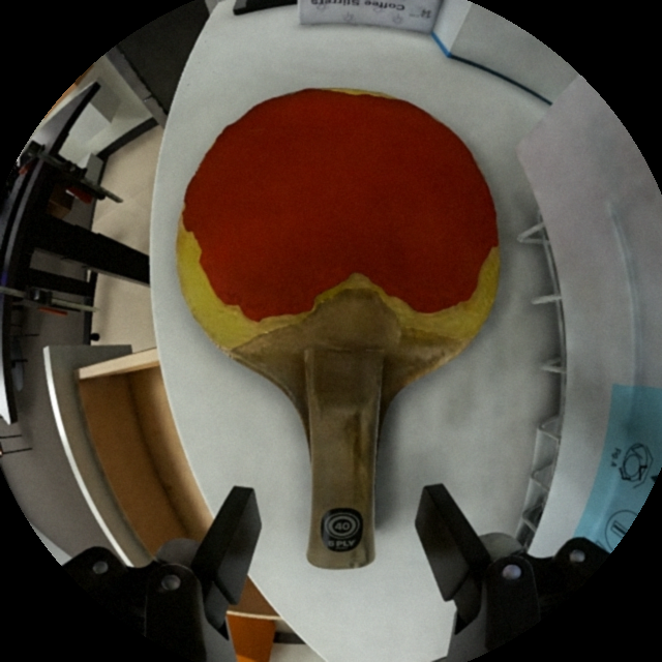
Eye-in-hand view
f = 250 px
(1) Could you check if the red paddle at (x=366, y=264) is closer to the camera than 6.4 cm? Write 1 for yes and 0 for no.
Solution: 0
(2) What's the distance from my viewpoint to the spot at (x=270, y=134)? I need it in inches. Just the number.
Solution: 3.6
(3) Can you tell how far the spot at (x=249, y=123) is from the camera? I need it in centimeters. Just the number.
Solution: 9.2
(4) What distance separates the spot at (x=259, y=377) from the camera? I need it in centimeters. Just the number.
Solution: 10.1
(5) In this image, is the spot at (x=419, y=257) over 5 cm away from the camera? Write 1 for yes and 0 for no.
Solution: 1
